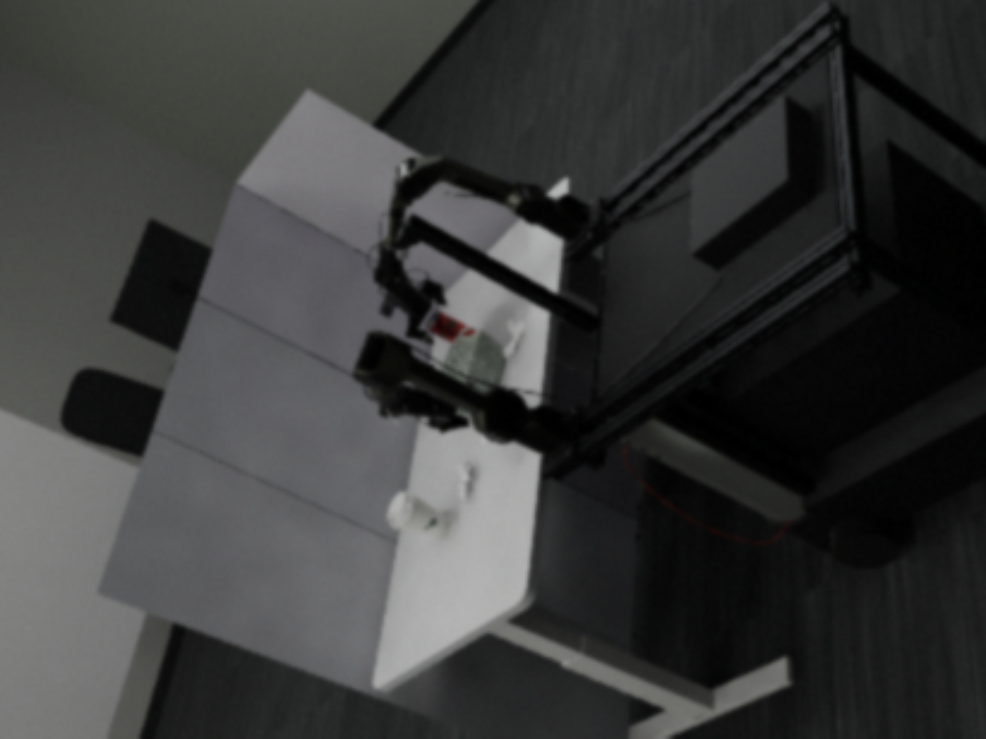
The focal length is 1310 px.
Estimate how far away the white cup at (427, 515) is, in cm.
296.8
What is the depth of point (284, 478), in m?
3.072
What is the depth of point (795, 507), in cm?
280.7
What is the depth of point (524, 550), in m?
2.625
